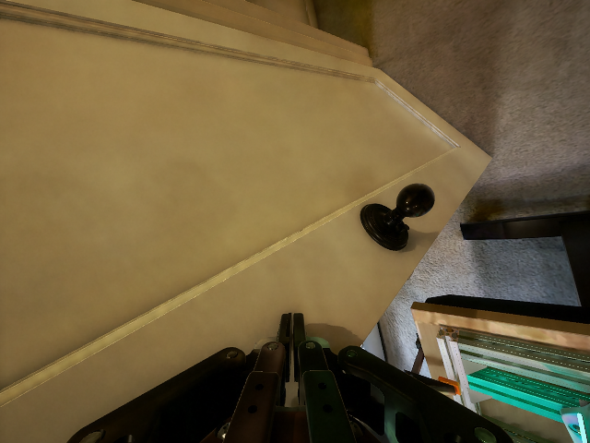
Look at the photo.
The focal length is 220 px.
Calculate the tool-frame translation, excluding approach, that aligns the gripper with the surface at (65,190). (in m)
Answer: Move 0.168 meters left and 0.094 meters up.
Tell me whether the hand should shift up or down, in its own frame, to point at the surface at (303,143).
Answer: Shift up.
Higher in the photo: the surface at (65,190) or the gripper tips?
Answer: In the photo, the surface at (65,190) appears higher than the gripper tips.
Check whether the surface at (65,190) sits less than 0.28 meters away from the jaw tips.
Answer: Yep.
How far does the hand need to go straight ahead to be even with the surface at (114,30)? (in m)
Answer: Estimated 0.166 meters.
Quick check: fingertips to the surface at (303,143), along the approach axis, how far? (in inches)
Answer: Approximately 8.1 inches.
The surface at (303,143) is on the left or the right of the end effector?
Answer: Right.
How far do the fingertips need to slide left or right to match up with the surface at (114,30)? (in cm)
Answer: Roughly 24.7 centimeters left for the surface at (114,30).
